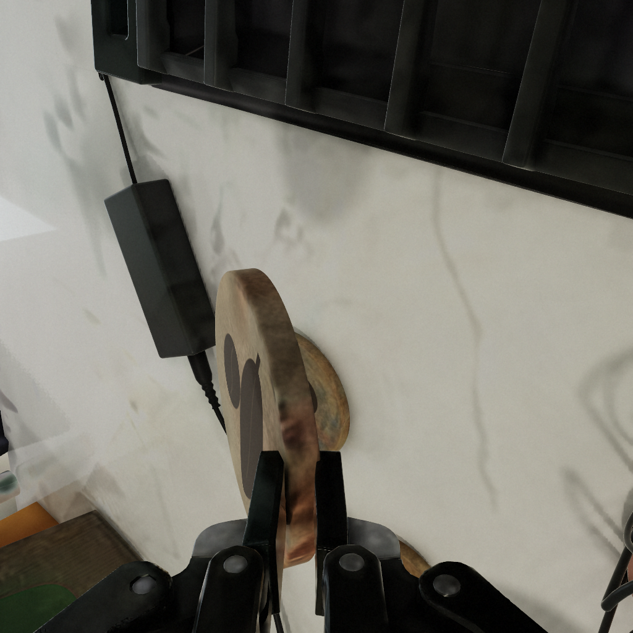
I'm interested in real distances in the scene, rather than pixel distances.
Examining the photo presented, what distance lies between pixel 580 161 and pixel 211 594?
0.659 ft

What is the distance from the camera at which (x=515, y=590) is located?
343 millimetres

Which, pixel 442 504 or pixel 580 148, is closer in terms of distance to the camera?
pixel 580 148

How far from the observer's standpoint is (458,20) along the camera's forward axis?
11.32 inches

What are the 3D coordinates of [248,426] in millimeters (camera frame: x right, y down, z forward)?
(-23, 37, 201)

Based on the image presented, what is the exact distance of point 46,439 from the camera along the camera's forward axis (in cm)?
75.2

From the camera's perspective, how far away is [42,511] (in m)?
0.83

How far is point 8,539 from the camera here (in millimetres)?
782

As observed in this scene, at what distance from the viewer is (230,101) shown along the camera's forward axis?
36.0 centimetres

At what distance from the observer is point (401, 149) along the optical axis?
298 millimetres

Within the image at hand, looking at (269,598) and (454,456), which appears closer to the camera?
(269,598)

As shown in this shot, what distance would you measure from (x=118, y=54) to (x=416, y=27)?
222mm

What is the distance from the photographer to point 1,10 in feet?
1.69

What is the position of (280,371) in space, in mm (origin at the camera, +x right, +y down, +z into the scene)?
(-9, 15, 161)

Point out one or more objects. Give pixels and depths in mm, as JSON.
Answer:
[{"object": "black stovetop", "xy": [594, 169], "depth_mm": 229}, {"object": "black power adapter", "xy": [149, 264], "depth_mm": 428}]

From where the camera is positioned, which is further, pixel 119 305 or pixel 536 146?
pixel 119 305

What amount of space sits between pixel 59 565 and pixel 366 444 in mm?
431

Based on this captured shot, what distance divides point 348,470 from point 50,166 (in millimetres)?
377
